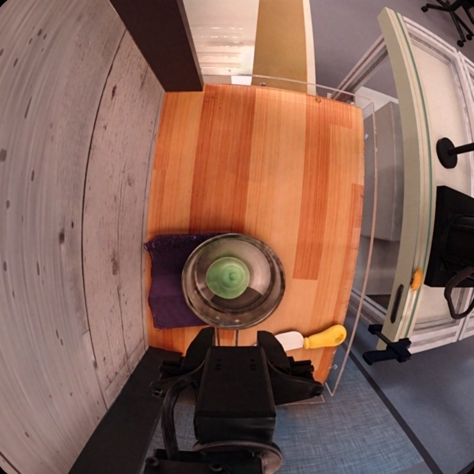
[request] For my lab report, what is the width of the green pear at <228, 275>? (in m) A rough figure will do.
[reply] Best guess: 0.04 metres.
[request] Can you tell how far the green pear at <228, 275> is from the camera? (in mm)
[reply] It's about 186 millimetres away.
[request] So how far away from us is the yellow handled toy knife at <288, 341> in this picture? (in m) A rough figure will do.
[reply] The yellow handled toy knife at <288, 341> sits about 0.25 metres away.
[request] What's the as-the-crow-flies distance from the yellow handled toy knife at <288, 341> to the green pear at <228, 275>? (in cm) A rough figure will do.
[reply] Roughly 13 centimetres in a straight line.
